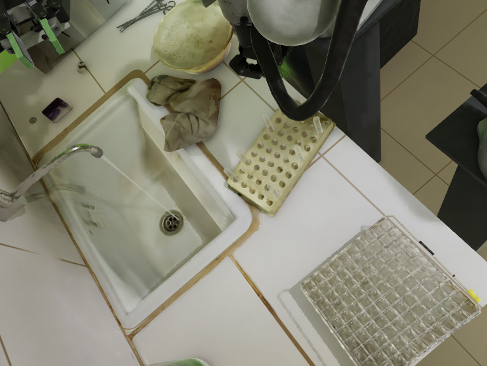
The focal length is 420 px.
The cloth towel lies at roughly 957 millimetres from the camera.
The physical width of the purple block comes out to 59 millimetres.
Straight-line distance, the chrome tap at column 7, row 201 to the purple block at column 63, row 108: 391 millimetres.
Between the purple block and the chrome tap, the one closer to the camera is the chrome tap.
